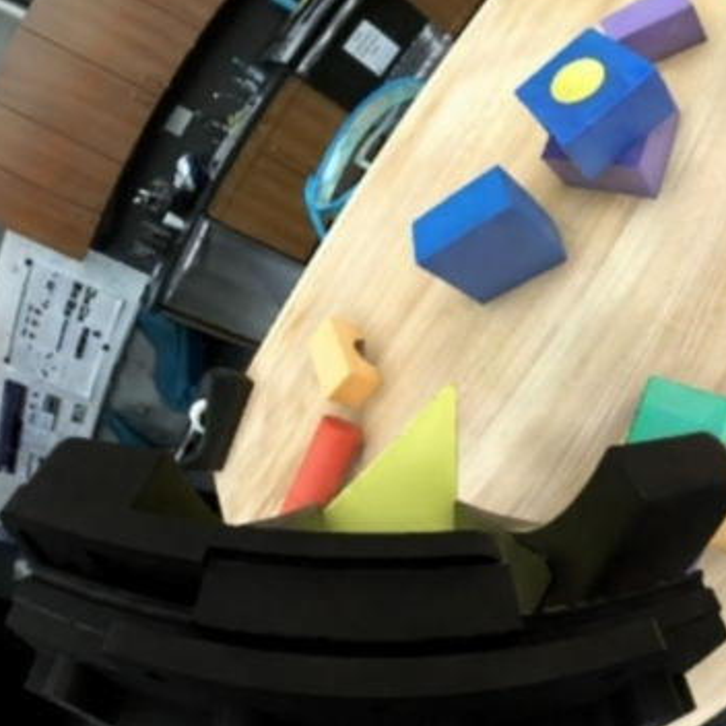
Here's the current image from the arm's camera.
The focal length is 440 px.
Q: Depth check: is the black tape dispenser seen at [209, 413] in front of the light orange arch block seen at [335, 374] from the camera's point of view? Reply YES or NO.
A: NO
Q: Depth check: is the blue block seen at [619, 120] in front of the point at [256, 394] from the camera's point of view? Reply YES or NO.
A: YES
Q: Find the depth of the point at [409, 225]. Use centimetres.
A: 41 centimetres or so.
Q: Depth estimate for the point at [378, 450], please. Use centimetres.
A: Around 36 centimetres.
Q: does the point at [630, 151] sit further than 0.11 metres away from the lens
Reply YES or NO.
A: YES
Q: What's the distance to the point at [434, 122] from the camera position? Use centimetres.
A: Maybe 43 centimetres.
